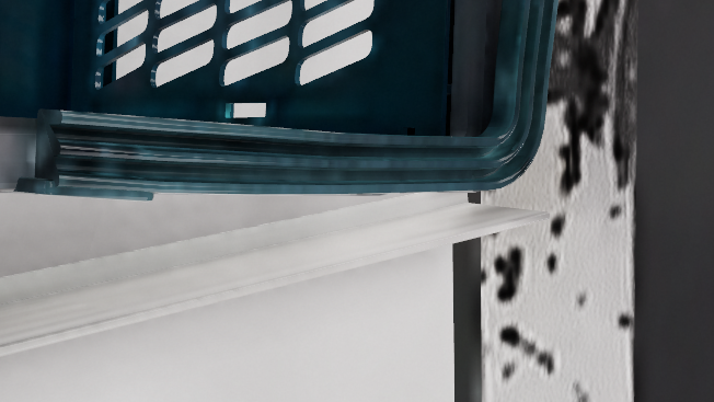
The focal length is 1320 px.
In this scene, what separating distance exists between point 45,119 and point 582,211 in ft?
6.146

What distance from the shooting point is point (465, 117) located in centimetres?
28.3

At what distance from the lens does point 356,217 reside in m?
0.543

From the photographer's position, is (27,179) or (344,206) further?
(344,206)

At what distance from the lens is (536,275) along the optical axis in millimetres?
1952

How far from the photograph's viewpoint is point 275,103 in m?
0.321

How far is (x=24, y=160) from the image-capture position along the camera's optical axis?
196mm

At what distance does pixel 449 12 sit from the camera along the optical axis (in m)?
0.287

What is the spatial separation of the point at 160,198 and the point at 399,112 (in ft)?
0.634

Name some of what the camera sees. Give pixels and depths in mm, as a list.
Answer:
- dark blue crate (451,32): 294 mm
- white strip (222,273): 462 mm

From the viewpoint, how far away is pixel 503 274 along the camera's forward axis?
6.209 ft

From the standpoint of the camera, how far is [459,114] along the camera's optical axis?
11.19 inches

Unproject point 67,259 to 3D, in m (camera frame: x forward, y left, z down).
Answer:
(0.443, 0.098, 0.020)

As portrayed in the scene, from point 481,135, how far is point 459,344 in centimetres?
157.9

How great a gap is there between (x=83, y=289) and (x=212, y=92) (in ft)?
0.438

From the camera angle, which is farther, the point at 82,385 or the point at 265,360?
the point at 265,360

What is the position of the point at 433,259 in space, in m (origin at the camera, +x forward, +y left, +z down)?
(0.585, -0.034, 0.026)
